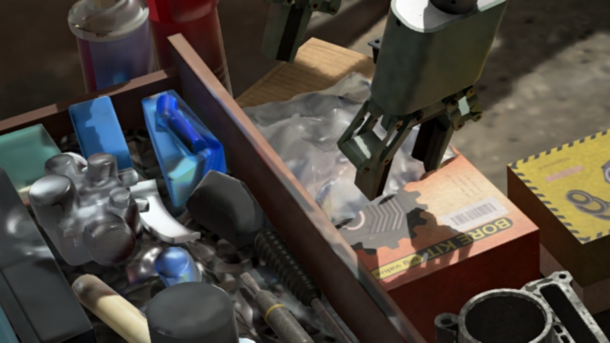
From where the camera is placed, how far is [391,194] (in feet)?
5.192

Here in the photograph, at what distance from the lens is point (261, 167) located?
1.534 meters

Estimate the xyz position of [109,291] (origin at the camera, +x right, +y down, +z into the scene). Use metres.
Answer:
(-0.147, 0.091, 1.440)

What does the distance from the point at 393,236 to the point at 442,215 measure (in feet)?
0.154

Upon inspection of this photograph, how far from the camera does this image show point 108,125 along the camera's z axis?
1611 mm

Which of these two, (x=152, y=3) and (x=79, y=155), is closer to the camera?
(x=79, y=155)

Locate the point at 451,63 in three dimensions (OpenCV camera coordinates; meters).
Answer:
(0.109, -0.080, 1.418)

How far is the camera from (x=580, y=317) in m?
1.464

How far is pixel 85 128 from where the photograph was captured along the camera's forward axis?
1.611 metres

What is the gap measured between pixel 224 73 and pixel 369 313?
1.413ft

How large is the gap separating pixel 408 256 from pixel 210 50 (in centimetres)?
32.4

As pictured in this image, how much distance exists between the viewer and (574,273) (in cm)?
155.2

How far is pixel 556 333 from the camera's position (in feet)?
4.752

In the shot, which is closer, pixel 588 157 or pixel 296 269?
pixel 296 269

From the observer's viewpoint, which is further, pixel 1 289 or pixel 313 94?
pixel 313 94

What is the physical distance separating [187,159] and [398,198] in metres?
0.178

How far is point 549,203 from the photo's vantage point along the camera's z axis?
156.4cm

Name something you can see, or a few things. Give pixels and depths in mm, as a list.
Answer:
- grey screwdriver [281,323]: 1435 mm
- black ribbed screwdriver [277,248]: 1501 mm
- lumpy grey metal component [86,217]: 1488 mm
- dark grey angular block [235,201]: 1532 mm
